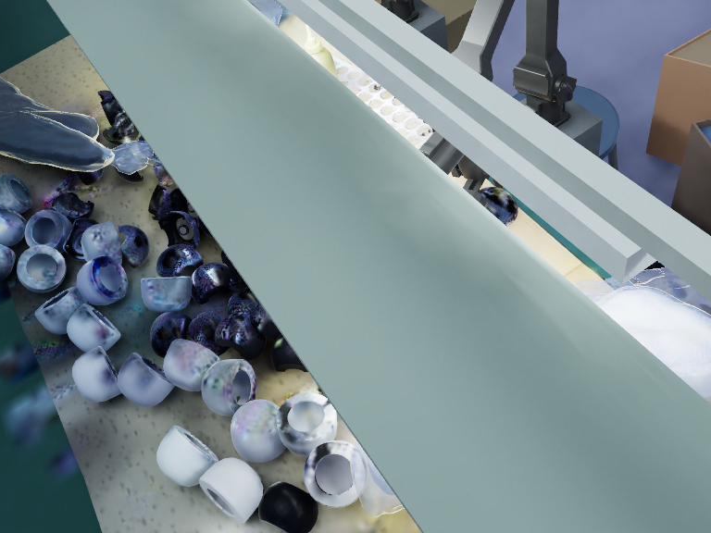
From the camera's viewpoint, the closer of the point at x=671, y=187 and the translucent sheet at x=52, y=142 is the translucent sheet at x=52, y=142.
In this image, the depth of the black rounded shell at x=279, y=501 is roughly 0.95 m.
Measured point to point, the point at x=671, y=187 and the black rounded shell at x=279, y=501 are 1.60 m apart.
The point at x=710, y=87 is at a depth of 1.87 m.
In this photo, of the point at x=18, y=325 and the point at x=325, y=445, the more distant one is the point at x=18, y=325.
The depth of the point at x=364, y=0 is 0.72 m.
